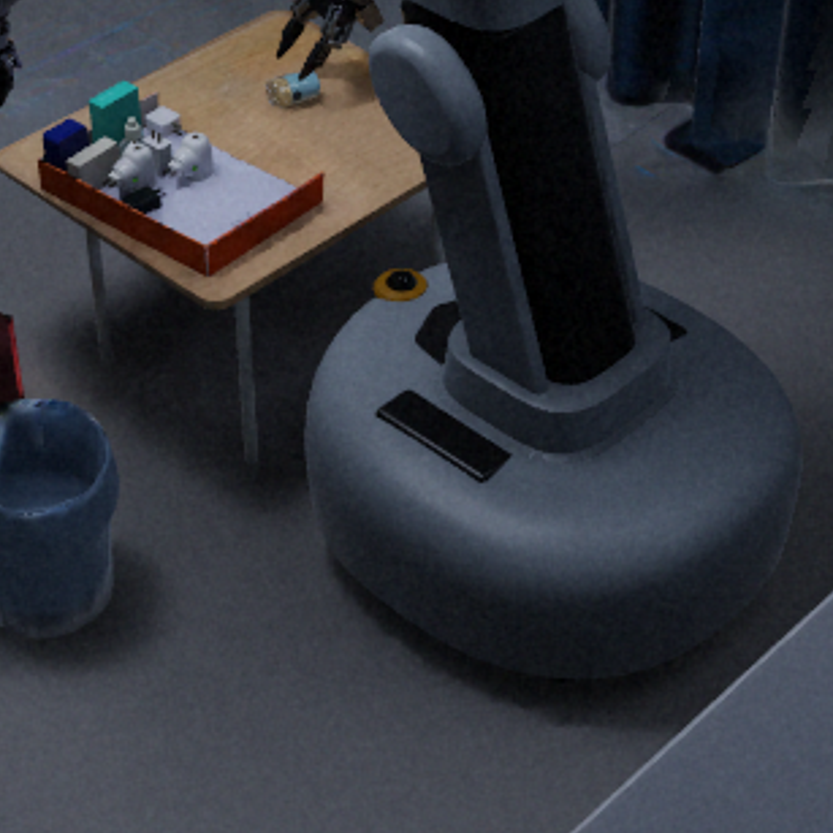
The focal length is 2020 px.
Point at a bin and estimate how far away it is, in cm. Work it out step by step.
Pixel: (28, 514)
Edges: (35, 398), (35, 636)
Span in the image = 636 − 398 = 238 px
True span ≈ 29.5 cm
Depth = focal length × true span ÷ span in the image = 2020 × 29.5 ÷ 238 = 250.4 cm
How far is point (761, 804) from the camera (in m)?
1.82
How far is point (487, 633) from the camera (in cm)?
236.8
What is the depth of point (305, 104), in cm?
282.6
